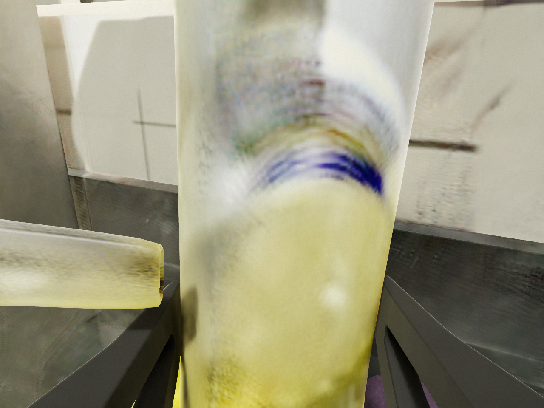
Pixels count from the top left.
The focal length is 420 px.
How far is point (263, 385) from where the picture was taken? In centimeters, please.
about 10.1 centimeters
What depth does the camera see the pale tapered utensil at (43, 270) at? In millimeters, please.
about 81 millimeters
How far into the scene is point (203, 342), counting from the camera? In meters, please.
about 0.105 meters
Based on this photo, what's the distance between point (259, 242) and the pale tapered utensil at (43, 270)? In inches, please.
about 1.7 inches
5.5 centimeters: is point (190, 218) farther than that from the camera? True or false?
true
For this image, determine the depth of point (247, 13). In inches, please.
about 2.9 inches
